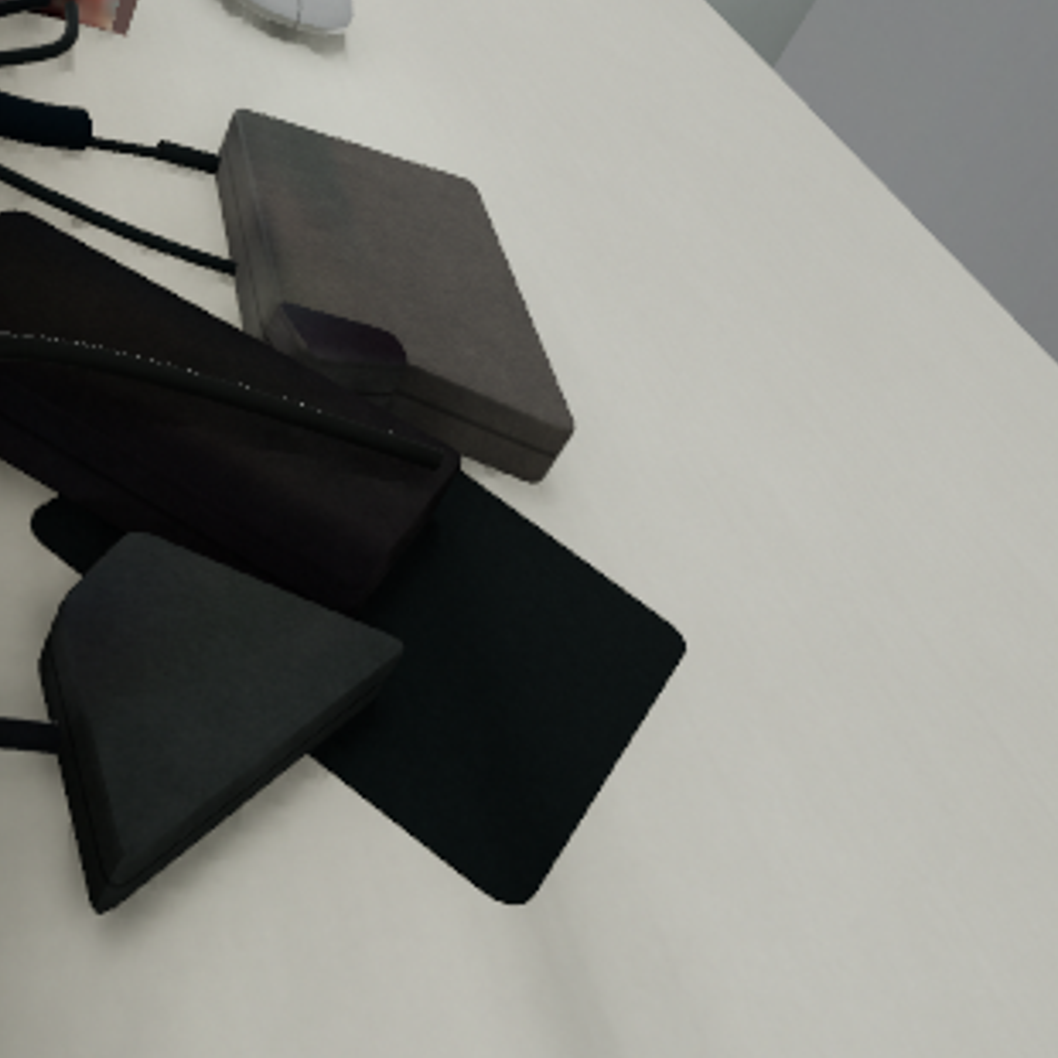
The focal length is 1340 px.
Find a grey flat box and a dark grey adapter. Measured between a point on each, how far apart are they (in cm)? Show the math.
Grey flat box: at (414, 278), depth ~ 48.0 cm
Dark grey adapter: at (179, 639), depth ~ 30.0 cm
Difference across the image ~ 13.3 cm
Depth difference = 48.0 - 30.0 = 18.0 cm
Distance = sqrt(difference across the image**2 + depth difference**2) = sqrt(13.3**2 + 18.0**2) = 22.4 cm
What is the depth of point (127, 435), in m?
0.340
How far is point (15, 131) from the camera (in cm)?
47.1
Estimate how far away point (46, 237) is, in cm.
39.2
